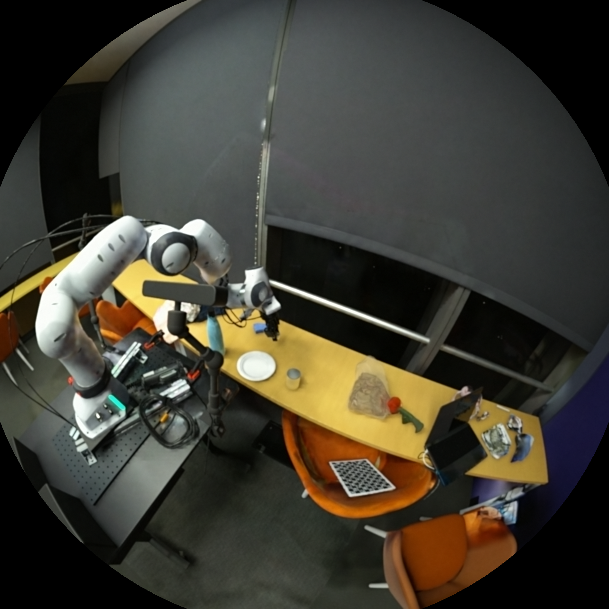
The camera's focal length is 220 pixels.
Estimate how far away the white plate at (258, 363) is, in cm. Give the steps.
Actual size ≈ 17.2 cm
Edges: (237, 365), (275, 365)
Size in pixels = 275 - 237 = 38 px
Distance = focal length * actual size / size in pixels = 220 * 17.2 / 38 = 99.6 cm
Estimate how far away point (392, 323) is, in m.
1.076
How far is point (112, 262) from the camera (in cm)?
34.4
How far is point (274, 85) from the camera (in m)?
0.687
